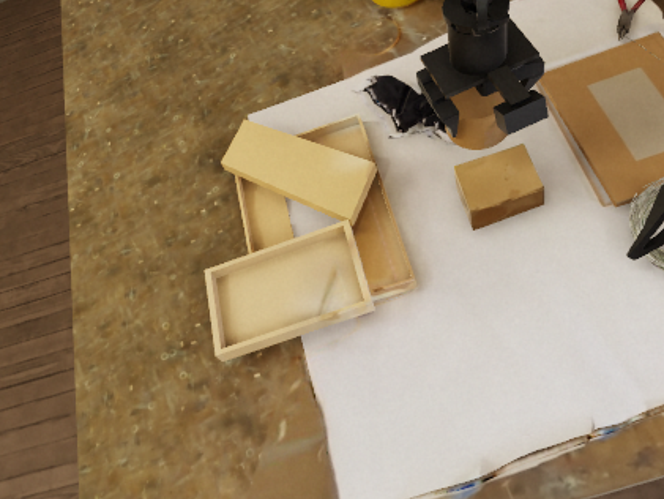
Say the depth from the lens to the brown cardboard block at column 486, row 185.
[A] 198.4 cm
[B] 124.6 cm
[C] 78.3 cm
[C] 78.3 cm
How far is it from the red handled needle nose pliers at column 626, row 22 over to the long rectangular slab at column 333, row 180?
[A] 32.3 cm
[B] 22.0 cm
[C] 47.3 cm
[C] 47.3 cm
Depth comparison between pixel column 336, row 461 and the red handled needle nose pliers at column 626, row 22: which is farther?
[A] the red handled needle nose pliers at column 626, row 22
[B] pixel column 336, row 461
[A] the red handled needle nose pliers at column 626, row 22
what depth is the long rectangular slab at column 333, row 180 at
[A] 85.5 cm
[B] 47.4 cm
[A] 85.5 cm
